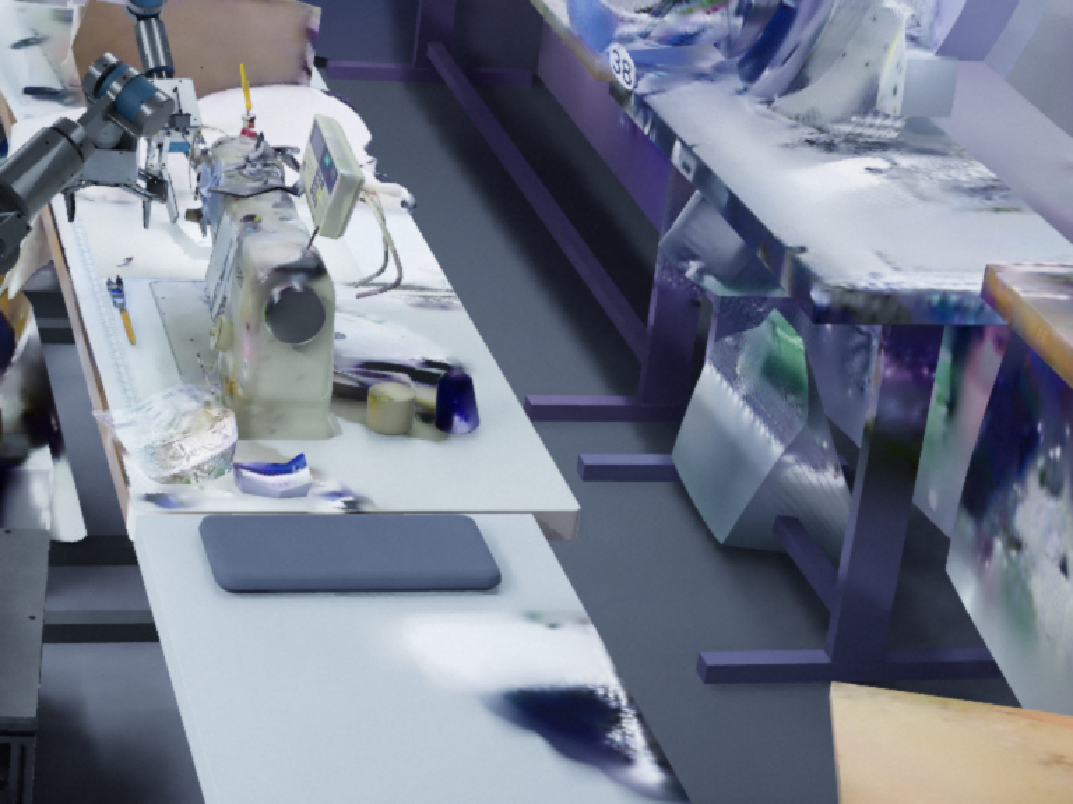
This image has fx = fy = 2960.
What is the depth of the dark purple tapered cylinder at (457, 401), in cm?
374.6
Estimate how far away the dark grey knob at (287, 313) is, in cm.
356.1
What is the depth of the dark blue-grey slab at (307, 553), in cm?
341.5
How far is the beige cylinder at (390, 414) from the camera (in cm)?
390.9
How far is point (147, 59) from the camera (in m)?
4.362
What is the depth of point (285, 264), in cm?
358.9
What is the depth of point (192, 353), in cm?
390.3
